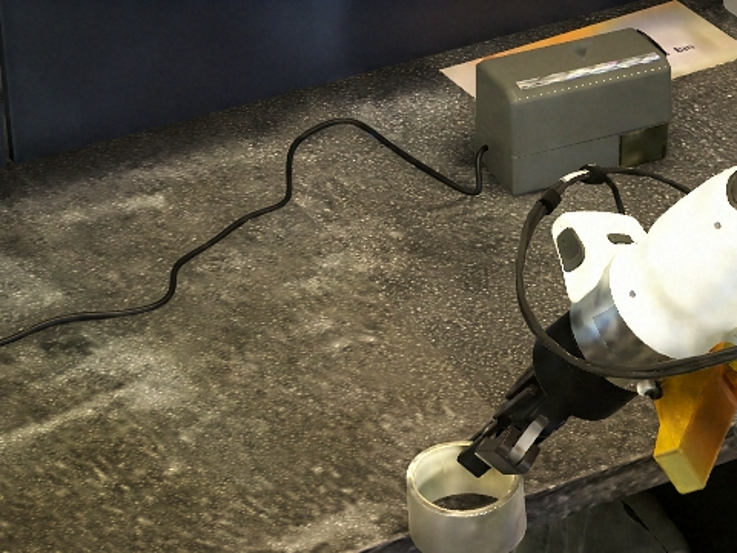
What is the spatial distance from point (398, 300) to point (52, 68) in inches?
15.59

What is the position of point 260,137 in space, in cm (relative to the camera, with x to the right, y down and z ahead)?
(-9.7, -12.5, 244.7)

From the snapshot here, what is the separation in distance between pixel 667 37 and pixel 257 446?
73.6 centimetres

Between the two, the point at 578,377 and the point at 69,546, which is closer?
the point at 578,377

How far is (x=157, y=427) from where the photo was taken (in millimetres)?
2082

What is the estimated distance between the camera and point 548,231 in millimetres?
2308

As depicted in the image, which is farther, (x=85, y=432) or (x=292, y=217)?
(x=292, y=217)

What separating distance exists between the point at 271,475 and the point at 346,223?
356 millimetres

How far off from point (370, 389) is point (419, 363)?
5.2cm

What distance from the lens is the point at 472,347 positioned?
85.23 inches

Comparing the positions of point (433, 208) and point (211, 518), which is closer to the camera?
point (211, 518)

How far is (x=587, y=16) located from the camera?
2632mm

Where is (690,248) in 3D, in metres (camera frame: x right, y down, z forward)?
(0.204, -0.018, 1.726)

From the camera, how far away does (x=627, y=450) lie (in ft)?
6.72

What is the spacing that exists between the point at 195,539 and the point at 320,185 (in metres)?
0.50

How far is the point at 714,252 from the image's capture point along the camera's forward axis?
171.5 centimetres

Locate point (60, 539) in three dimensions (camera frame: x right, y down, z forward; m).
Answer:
(-0.223, 0.190, 1.969)

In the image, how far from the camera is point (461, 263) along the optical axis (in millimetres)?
2268

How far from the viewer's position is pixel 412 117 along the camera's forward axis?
2473 millimetres

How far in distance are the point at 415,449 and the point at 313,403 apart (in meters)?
0.10

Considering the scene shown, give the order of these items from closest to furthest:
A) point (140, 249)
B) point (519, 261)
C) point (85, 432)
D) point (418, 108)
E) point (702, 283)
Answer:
point (702, 283)
point (519, 261)
point (85, 432)
point (140, 249)
point (418, 108)

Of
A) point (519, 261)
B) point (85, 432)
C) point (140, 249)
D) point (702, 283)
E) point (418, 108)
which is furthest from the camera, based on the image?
point (418, 108)

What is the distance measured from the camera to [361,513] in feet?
6.53
